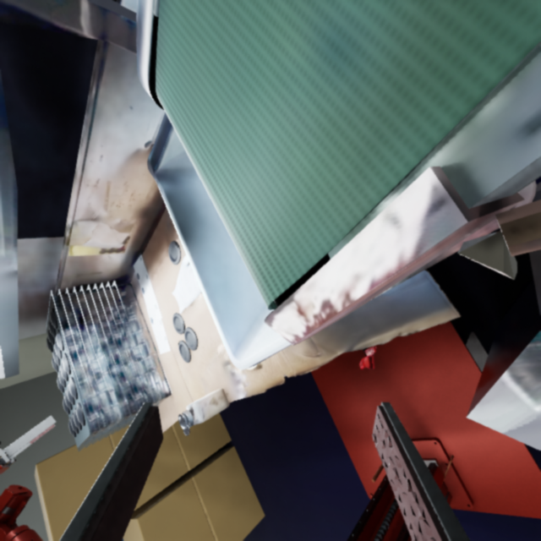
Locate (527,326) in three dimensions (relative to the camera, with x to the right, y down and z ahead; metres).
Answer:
(0.452, 0.099, 0.492)

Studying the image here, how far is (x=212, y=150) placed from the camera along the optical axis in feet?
0.926

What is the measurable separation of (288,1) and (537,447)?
2.066ft

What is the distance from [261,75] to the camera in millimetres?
211

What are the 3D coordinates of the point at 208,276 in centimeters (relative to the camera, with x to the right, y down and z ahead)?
(-11.3, 1.2, 51.0)

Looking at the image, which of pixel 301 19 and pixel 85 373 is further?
pixel 85 373

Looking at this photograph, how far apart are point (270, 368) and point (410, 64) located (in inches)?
21.15

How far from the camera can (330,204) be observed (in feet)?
0.642

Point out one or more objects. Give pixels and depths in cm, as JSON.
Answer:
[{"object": "dispenser bottle", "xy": [214, 407], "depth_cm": 67.1}, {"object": "printed paper sheets", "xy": [144, 275], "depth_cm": 95.0}]

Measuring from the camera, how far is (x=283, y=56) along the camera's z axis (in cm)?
19.2

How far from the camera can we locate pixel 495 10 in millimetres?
113

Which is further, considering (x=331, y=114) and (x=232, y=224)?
(x=232, y=224)

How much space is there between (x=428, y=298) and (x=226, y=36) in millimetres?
356

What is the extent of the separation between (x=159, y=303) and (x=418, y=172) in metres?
0.878

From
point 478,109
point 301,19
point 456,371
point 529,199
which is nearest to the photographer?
point 478,109

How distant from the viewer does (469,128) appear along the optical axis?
0.411 feet

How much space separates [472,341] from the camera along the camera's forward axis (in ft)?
2.803

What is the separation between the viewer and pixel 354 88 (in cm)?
16.3
